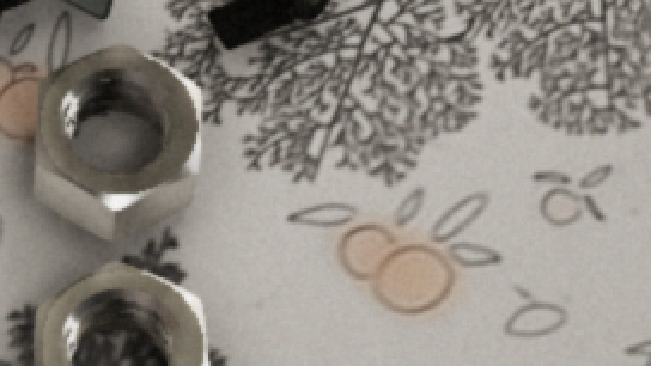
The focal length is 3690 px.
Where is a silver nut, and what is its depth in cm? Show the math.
Pixel: (61, 316)
Endpoints: (36, 313), (203, 313)
Apparent size = 203 - 36 = 167 px
Real size ~ 2.3 cm
Depth = focal length * real size / apparent size = 3690 * 2.3 / 167 = 50.8 cm
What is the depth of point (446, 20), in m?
0.538
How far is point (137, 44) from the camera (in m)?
0.534
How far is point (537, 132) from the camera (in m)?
0.530
